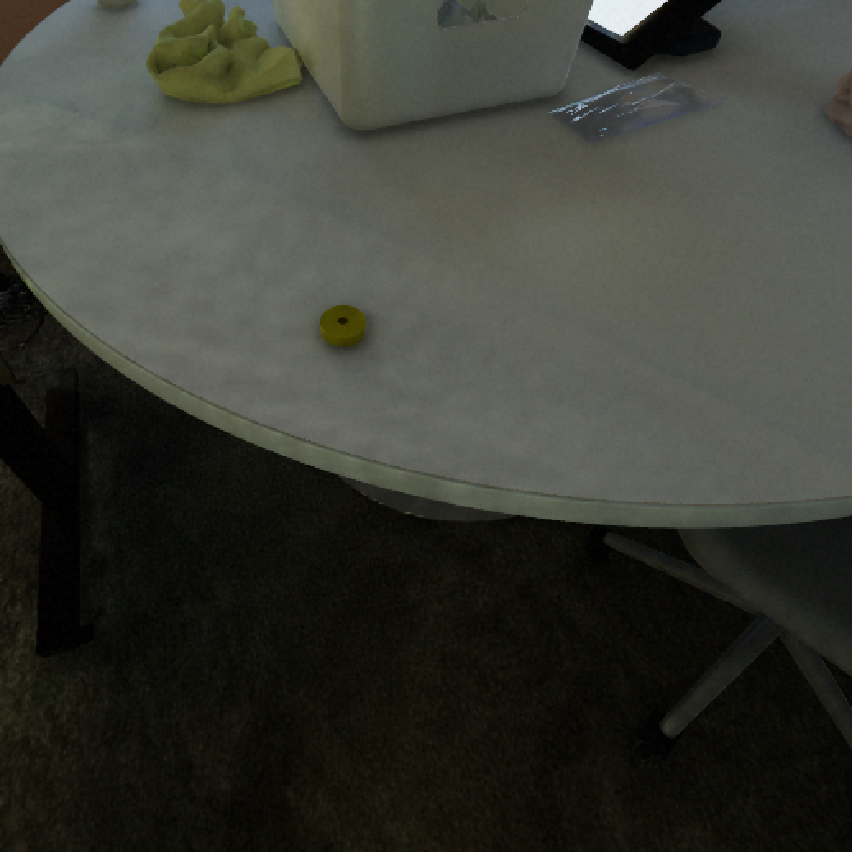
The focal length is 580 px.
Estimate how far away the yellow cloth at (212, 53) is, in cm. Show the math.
Actual span ≈ 17.3 cm
Edge pixels: (159, 34), (296, 84)
Span in the image = √((296 - 159)² + (84 - 34)²) = 146 px
Distance from the camera = focal length · actual span / span in the image = 580 · 17.3 / 146 = 68.7 cm
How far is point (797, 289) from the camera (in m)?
0.482
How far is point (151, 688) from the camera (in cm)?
96.7
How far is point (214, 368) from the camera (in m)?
0.442
